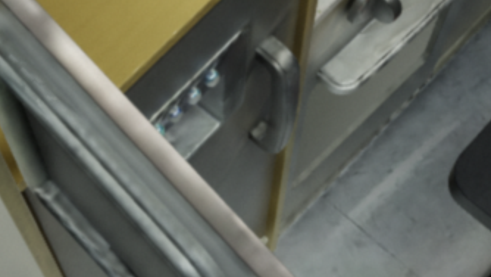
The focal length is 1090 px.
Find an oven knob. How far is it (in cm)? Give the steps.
Location: (384, 11)
Endpoints: (363, 6), (400, 6)
Span in the image = 400 - 363 = 37 px
Actual span: about 3.1 cm
Distance = focal length * actual span / span in the image = 1090 * 3.1 / 37 = 91.3 cm
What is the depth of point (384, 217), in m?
1.397
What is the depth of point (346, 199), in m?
1.403
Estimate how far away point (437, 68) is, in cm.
142.0
